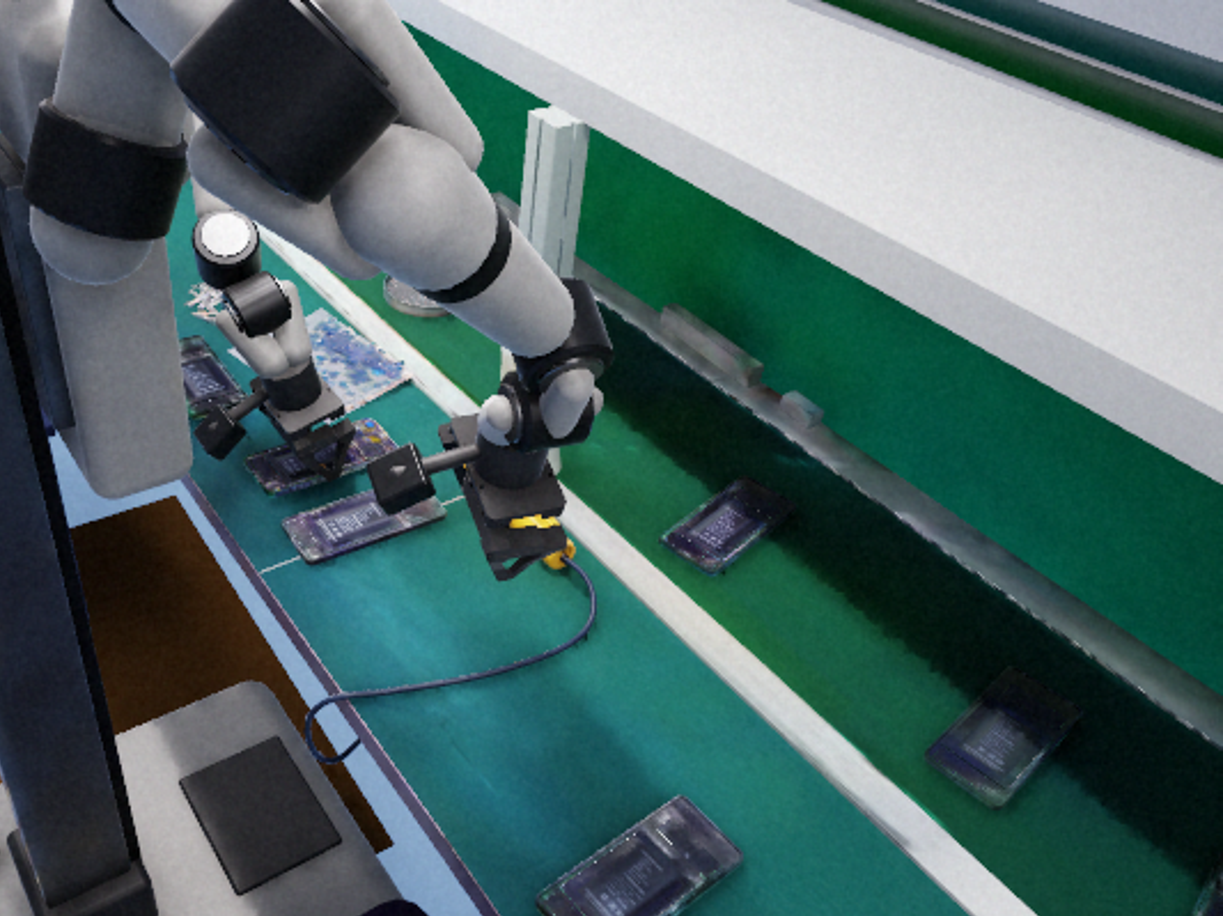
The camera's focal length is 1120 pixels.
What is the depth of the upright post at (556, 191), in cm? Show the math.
Physical size ~ 5.6 cm
Endpoints: (523, 188), (582, 194)
Apparent size = sqrt((582 - 523)**2 + (194 - 188)**2) = 59 px
Distance = focal length * physical size / apparent size = 1120 * 5.6 / 59 = 106.3 cm
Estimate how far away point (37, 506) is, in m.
0.97
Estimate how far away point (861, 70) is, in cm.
104.1
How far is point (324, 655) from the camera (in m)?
1.02
